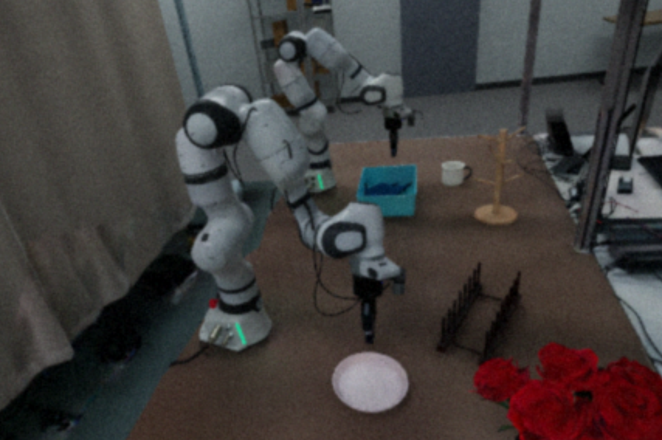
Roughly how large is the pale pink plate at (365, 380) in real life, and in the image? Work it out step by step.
Real size ≈ 18.1 cm
Edges: (333, 382), (407, 382)
Size in pixels = 407 - 333 = 74 px
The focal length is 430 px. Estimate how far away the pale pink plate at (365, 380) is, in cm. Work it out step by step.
Distance = focal length · real size / size in pixels = 430 · 18.1 / 74 = 105.2 cm
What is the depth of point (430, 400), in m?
1.016
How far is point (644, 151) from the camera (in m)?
1.934
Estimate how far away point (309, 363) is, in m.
1.179
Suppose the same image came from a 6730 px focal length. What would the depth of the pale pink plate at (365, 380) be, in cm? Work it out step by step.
Distance = focal length · real size / size in pixels = 6730 · 18.1 / 74 = 1646.1 cm
